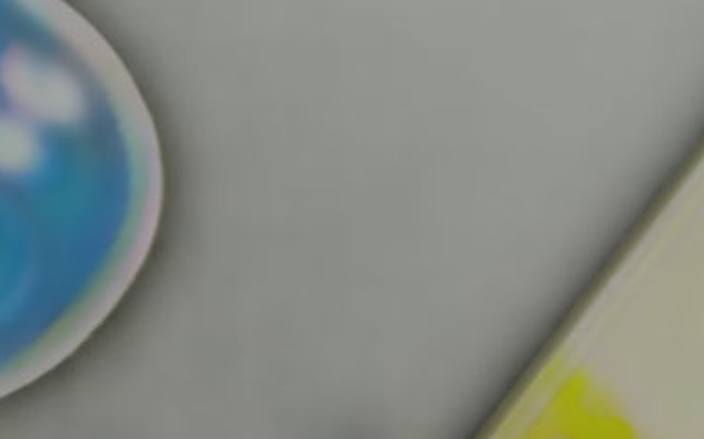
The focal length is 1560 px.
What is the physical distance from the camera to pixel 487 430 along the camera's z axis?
0.153 metres

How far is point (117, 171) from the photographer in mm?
152

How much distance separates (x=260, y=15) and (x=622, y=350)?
0.049m

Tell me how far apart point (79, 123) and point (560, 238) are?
49mm

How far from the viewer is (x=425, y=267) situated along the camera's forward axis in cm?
15.8

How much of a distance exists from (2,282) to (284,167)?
30 mm

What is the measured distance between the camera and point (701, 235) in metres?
0.152

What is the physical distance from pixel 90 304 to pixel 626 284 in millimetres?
52

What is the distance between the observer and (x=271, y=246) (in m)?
0.157

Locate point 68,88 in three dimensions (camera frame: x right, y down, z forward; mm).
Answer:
(-28, -13, 152)

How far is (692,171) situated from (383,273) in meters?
0.032

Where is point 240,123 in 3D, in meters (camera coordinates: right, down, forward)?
(-0.011, -0.010, 0.157)

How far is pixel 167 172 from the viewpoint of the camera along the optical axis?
0.156 meters

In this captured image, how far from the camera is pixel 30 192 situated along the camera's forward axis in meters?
0.151

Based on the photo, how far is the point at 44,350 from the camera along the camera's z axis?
15.1 centimetres

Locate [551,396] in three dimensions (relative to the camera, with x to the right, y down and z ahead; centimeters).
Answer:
(1.9, 1.7, 15.0)

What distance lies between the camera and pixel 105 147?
0.152 m

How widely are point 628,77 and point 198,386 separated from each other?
0.053 meters
